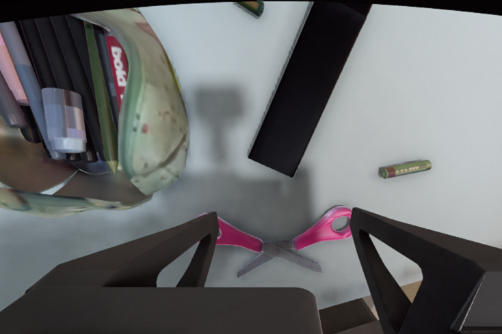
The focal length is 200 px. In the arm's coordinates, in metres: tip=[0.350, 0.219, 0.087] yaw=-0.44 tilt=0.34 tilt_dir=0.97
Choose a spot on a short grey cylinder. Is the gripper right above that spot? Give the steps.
Short grey cylinder: pixel (64, 121)
Going straight down, the gripper lands at: (278, 199)
Gap right in the image ≈ -0.153 m
Gap up in the image ≈ 0.064 m
Image right, in the arm's axes = (cos(yaw), sin(yaw)) = (cos(-0.44), sin(-0.44)) = (0.905, -0.426)
Image up, in the arm's axes = (-sin(yaw), cos(yaw)) = (0.426, 0.905)
Move = gap right · image right + gap up · image up = -0.153 · (0.905, -0.426) + 0.064 · (0.426, 0.905) = (-0.111, 0.123) m
Target = tip + move = (0.350, 0.219) + (-0.111, 0.123) = (0.239, 0.342) m
Length of the move = √((-0.111)² + 0.123²) = 0.166 m
Lined up (within 0.02 m)? 0.166 ≥ 0.02, so no
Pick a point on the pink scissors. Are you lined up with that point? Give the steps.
Pink scissors: pixel (227, 229)
Going straight down, the gripper lands at: (278, 199)
Gap right in the image ≈ -0.047 m
Gap up in the image ≈ -0.025 m
Image right, in the arm's axes = (cos(yaw), sin(yaw)) = (cos(-0.44), sin(-0.44)) = (0.905, -0.426)
Image up, in the arm's axes = (-sin(yaw), cos(yaw)) = (0.426, 0.905)
Move = gap right · image right + gap up · image up = -0.047 · (0.905, -0.426) + (-0.025) · (0.426, 0.905) = (-0.053, -0.003) m
Target = tip + move = (0.350, 0.219) + (-0.053, -0.003) = (0.297, 0.216) m
Length of the move = √((-0.053)² + (-0.003)²) = 0.053 m
Lined up (within 0.02 m)? 0.053 ≥ 0.02, so no
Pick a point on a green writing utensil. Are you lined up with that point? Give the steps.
Green writing utensil: pixel (105, 129)
Going straight down, the gripper lands at: (278, 199)
Gap right in the image ≈ -0.127 m
Gap up in the image ≈ 0.059 m
Image right, in the arm's axes = (cos(yaw), sin(yaw)) = (cos(-0.44), sin(-0.44)) = (0.905, -0.426)
Image up, in the arm's axes = (-sin(yaw), cos(yaw)) = (0.426, 0.905)
Move = gap right · image right + gap up · image up = -0.127 · (0.905, -0.426) + 0.059 · (0.426, 0.905) = (-0.090, 0.107) m
Target = tip + move = (0.350, 0.219) + (-0.090, 0.107) = (0.260, 0.326) m
Length of the move = √((-0.090)² + 0.107²) = 0.140 m
Lined up (within 0.02 m)? 0.140 ≥ 0.02, so no
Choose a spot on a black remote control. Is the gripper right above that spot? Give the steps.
Black remote control: pixel (308, 93)
Going straight down, the gripper lands at: (278, 199)
Gap right in the image ≈ 0.024 m
Gap up in the image ≈ 0.092 m
Image right, in the arm's axes = (cos(yaw), sin(yaw)) = (cos(-0.44), sin(-0.44)) = (0.905, -0.426)
Image up, in the arm's axes = (-sin(yaw), cos(yaw)) = (0.426, 0.905)
Move = gap right · image right + gap up · image up = 0.024 · (0.905, -0.426) + 0.092 · (0.426, 0.905) = (0.061, 0.073) m
Target = tip + move = (0.350, 0.219) + (0.061, 0.073) = (0.411, 0.292) m
Length of the move = √(0.061² + 0.073²) = 0.095 m
Lined up (within 0.02 m)? 0.095 ≥ 0.02, so no
